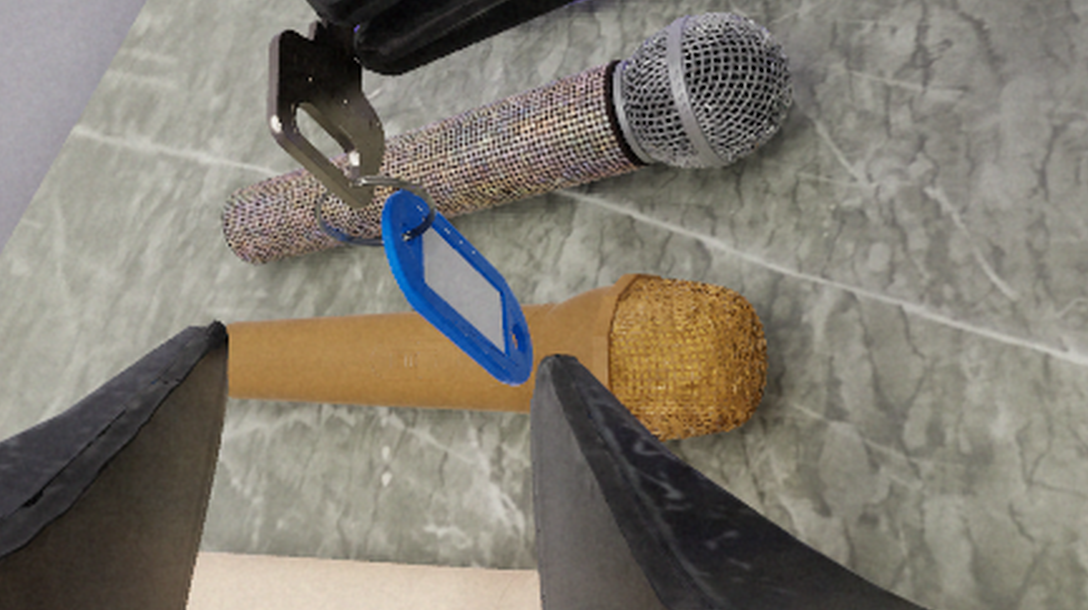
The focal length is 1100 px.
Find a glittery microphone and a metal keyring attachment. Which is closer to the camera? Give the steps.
Glittery microphone: at (677, 111), depth ~ 35.1 cm
Metal keyring attachment: at (310, 66), depth ~ 16.0 cm
Compare the depths: 16.0 < 35.1
Answer: metal keyring attachment
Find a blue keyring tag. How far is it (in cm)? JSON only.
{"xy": [443, 262], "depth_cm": 18.2}
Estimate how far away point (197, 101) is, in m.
0.616
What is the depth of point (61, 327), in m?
0.560
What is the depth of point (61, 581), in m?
0.086
